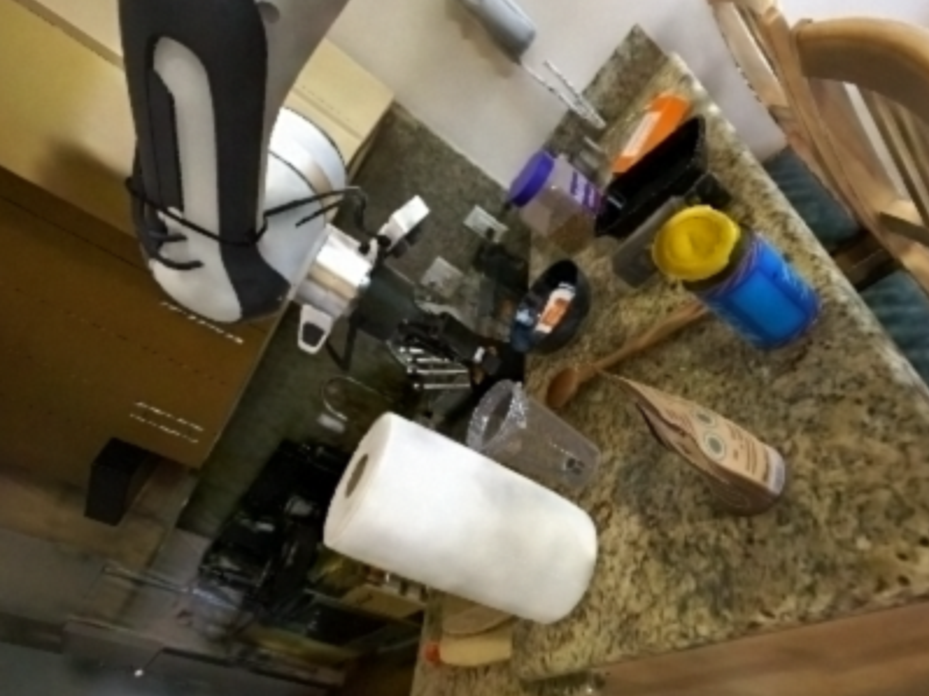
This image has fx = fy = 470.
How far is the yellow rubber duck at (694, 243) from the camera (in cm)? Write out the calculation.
Real size ≈ 6.5 cm
Edge pixels: (661, 226), (728, 260)
Apparent size = √((728 - 661)² + (260 - 226)²) = 75 px
Depth = focal length · real size / apparent size = 470 · 6.5 / 75 = 40.7 cm
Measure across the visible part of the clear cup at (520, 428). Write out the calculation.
Real size ≈ 17.4 cm
Edge pixels: (477, 406), (597, 467)
Apparent size = √((597 - 477)² + (467 - 406)²) = 135 px
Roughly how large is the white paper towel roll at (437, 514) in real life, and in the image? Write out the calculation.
Real size ≈ 29.6 cm
Edge pixels: (345, 473), (588, 581)
Apparent size = √((588 - 345)² + (581 - 473)²) = 266 px
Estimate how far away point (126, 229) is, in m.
0.918
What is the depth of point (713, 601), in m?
0.412
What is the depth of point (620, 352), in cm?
68.1
